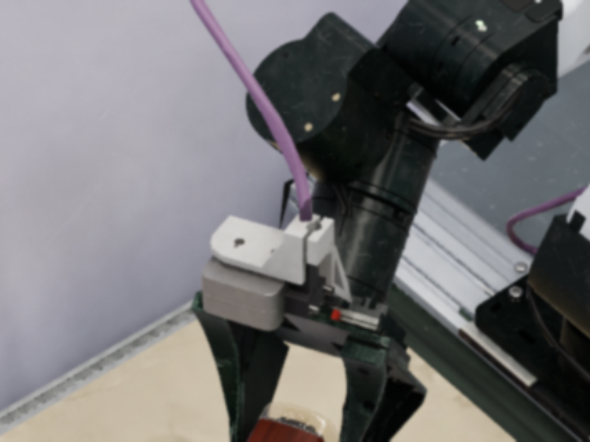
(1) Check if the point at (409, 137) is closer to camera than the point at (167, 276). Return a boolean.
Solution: true
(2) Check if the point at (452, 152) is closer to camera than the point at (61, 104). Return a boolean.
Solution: false
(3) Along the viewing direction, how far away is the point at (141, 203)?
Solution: roughly 1.42 m
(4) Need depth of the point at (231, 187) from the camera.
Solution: roughly 1.48 m
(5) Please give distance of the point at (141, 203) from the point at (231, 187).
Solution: roughly 0.09 m
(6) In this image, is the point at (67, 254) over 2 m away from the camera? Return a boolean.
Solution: false
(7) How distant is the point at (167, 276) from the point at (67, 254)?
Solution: roughly 0.12 m
